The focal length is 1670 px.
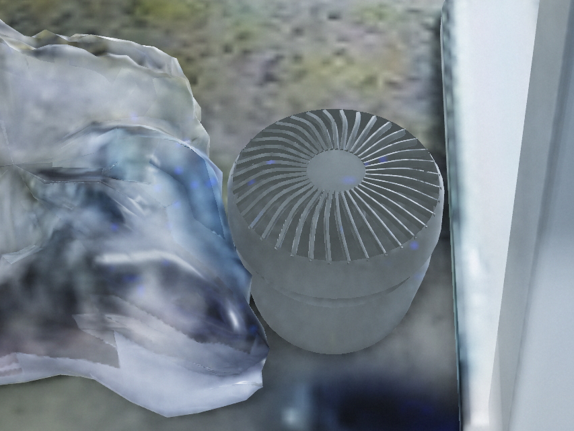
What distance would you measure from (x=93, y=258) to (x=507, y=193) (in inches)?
9.69

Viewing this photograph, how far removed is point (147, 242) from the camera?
33.11 inches

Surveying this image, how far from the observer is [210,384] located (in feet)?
2.766

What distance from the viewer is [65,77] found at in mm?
941

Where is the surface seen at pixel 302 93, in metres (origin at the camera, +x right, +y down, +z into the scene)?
(0.009, -0.075, 1.028)

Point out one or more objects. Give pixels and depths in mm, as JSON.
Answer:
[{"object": "grey vented cylinder", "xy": [369, 183], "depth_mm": 863}]

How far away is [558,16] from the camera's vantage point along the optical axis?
57.0cm

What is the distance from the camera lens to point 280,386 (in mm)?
893

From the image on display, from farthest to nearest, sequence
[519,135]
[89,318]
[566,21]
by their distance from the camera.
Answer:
[519,135], [89,318], [566,21]

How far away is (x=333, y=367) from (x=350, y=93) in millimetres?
201

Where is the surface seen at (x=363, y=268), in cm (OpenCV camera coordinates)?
(3.8, 2.6, 83.0)

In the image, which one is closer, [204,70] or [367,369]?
[367,369]

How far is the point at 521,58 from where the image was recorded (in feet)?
3.298

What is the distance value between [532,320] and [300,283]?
196mm

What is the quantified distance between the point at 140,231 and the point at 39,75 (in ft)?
0.477

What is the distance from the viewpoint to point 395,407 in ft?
2.905

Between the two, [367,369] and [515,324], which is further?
[367,369]

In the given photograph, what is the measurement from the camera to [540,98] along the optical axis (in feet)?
2.044
